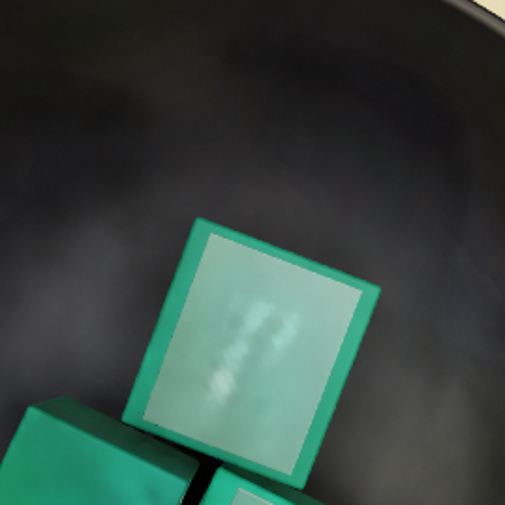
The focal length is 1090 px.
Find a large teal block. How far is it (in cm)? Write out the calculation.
Pixel: (256, 323)
Edge pixels: (211, 455), (289, 251)
Apparent size = √((289 - 211)² + (455 - 251)²) = 218 px
Real size ≈ 4.0 cm
Depth = focal length × real size / apparent size = 1090 × 4.0 / 218 = 20.0 cm
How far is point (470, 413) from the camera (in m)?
0.225
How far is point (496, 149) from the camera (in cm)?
19.1
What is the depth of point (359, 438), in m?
0.228
